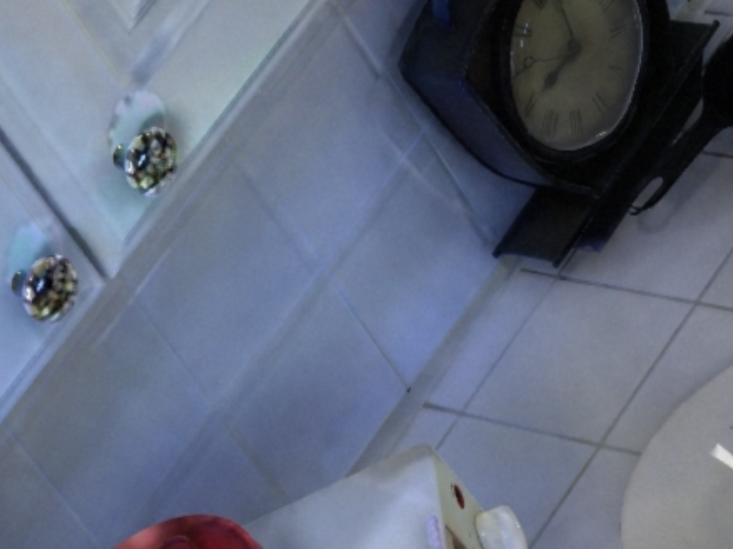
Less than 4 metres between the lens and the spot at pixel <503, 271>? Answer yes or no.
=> Yes
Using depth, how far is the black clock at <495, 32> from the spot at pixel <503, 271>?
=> Approximately 0.18 metres
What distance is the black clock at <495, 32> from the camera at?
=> Approximately 2.31 metres
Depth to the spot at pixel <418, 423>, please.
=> Approximately 2.36 metres
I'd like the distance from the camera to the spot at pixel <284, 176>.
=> Approximately 2.27 metres
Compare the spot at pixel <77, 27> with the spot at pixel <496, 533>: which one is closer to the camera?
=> The spot at pixel <77, 27>
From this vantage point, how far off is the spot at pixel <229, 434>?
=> Approximately 2.27 metres
